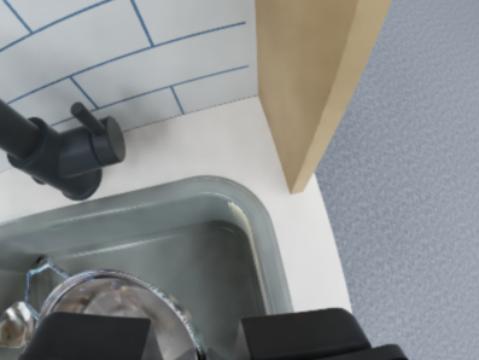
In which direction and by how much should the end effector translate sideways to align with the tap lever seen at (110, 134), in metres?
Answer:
0.050m left
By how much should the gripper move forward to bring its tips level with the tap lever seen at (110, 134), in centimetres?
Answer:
around 6.2cm
